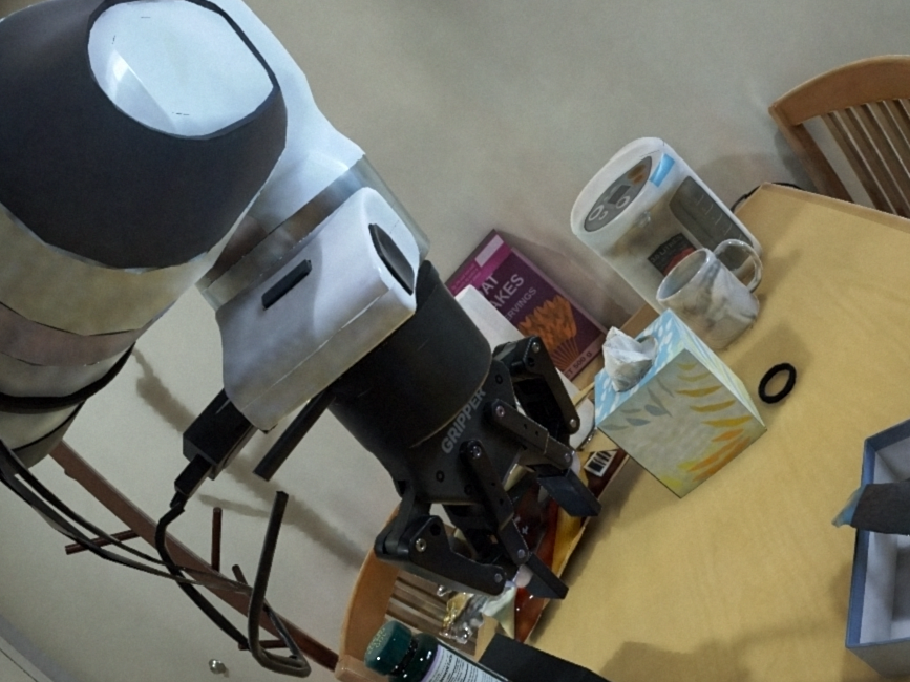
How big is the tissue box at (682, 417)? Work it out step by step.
Actual span ≈ 17.7 cm
Endpoints: (606, 341), (728, 463)
Span in pixels = √((728 - 606)² + (463 - 341)²) = 173 px
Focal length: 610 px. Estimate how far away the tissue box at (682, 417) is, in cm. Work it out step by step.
Distance = focal length · actual span / span in pixels = 610 · 17.7 / 173 = 62.4 cm
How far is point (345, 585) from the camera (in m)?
1.471
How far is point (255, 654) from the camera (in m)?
0.239
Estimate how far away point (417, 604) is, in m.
1.045
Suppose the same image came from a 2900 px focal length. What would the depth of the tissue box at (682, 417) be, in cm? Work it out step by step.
Distance = focal length · actual span / span in pixels = 2900 · 17.7 / 173 = 296.7 cm
